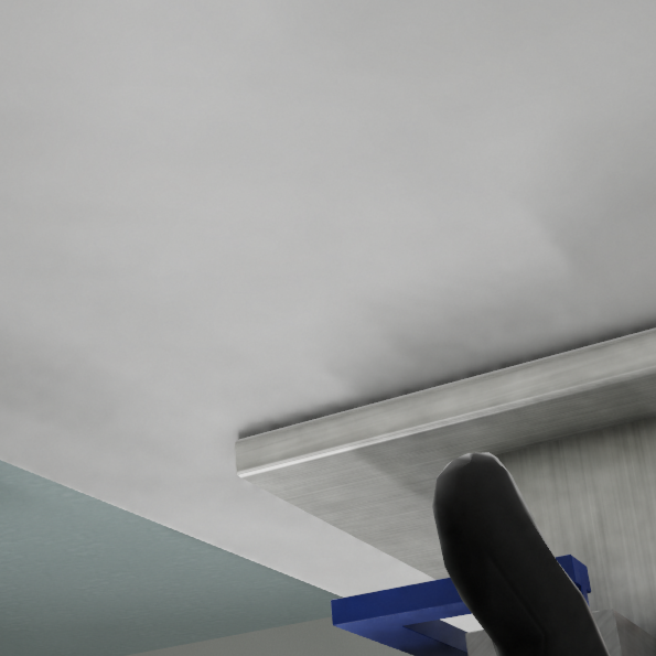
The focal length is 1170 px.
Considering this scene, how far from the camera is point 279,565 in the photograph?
1.387ft

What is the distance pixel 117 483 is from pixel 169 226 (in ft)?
0.455

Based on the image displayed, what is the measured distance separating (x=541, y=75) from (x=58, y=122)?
0.075 meters

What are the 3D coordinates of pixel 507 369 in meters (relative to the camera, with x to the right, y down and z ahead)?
(0.042, 0.010, 0.279)

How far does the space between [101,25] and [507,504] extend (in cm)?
8.9

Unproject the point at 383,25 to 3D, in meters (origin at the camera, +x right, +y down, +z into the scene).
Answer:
(0.008, -0.043, 0.171)

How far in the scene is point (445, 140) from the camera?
197 millimetres

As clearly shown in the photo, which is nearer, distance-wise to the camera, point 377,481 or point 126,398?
point 126,398

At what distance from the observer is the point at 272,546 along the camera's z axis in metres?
0.401

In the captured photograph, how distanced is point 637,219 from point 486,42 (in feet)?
0.212

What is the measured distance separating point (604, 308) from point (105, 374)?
0.112 m

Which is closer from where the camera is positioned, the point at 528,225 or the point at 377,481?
the point at 528,225

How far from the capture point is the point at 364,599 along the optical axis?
0.858 feet

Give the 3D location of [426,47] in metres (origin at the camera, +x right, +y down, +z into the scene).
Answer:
(0.014, -0.041, 0.176)

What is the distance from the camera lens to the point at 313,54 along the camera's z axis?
175 millimetres

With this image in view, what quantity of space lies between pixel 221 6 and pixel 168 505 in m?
0.216

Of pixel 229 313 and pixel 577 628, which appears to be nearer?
pixel 577 628

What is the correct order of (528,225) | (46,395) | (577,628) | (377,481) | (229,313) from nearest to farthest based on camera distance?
(577,628) < (528,225) < (229,313) < (46,395) < (377,481)

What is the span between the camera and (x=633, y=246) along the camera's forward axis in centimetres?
23.5

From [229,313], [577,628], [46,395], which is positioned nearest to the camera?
[577,628]

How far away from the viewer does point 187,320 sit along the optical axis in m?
0.246

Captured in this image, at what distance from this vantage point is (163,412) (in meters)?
0.290

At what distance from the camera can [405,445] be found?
0.955 ft
